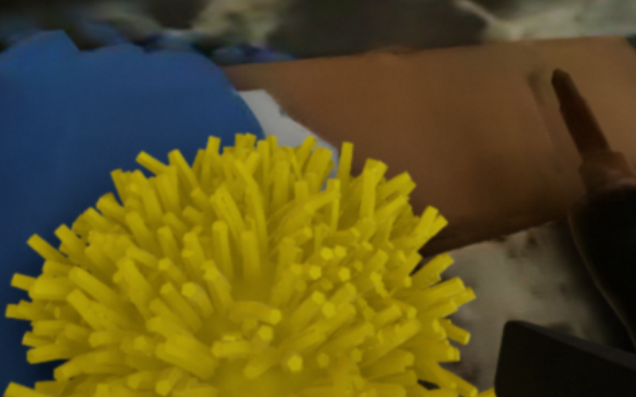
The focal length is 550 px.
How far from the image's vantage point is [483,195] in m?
0.173

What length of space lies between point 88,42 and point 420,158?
243mm

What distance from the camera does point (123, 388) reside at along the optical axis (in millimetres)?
91

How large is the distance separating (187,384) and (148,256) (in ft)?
0.083

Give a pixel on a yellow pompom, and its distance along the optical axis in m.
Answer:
[233, 319], 0.107 m

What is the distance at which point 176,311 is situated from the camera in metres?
0.101

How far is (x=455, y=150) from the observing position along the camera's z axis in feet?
0.602

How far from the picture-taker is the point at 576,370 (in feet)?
0.246

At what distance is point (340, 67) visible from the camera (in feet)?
0.670

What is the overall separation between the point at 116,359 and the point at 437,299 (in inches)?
2.51

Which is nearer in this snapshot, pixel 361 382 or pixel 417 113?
pixel 361 382

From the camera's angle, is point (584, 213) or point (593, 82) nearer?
point (584, 213)

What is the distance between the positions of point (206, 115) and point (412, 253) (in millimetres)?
91

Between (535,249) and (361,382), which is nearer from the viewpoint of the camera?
(361,382)

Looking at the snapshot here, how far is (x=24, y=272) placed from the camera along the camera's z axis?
0.446 feet

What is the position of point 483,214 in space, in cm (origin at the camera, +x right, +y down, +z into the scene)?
(4.8, 0.5, 16.8)

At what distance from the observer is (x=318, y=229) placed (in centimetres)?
11.7

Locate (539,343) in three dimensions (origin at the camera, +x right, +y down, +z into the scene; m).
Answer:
(0.032, 0.021, 0.083)
